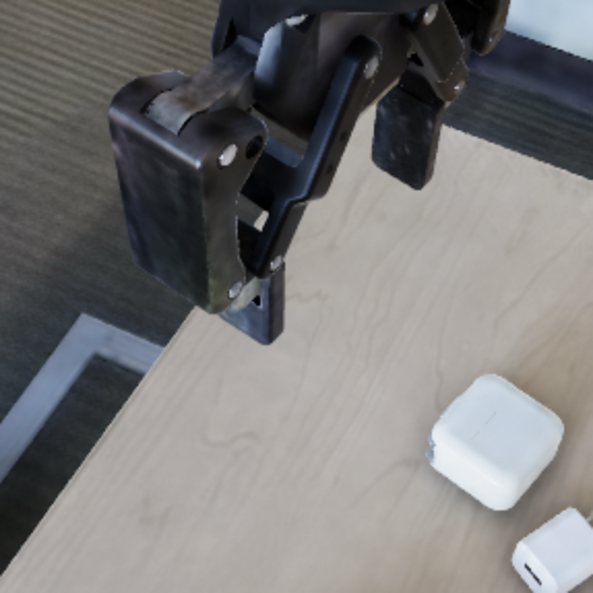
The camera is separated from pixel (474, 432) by 430 mm.
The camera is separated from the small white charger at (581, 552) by 398 mm.
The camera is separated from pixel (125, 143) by 237 mm.
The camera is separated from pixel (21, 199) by 1565 mm.
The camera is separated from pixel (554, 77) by 1636 mm.
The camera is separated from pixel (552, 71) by 1630 mm.
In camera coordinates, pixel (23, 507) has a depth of 1269 mm.
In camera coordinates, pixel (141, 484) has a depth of 454 mm.
